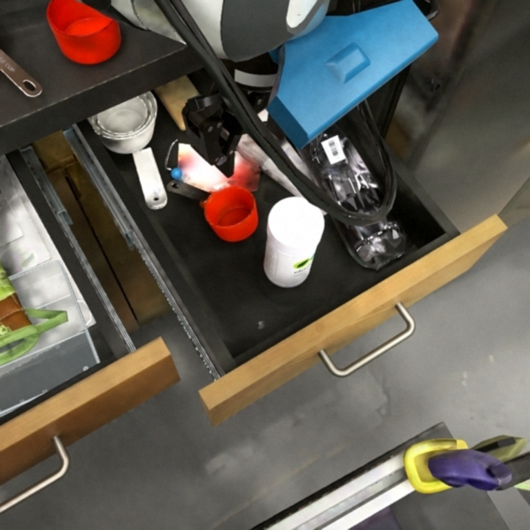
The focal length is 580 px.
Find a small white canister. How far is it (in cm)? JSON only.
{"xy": [277, 264], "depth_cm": 58.3}
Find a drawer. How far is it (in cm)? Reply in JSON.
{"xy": [59, 408], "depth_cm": 48.9}
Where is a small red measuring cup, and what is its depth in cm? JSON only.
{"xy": [230, 223], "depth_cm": 65.2}
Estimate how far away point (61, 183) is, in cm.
70.5
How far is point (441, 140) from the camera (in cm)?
67.7
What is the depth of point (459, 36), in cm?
52.6
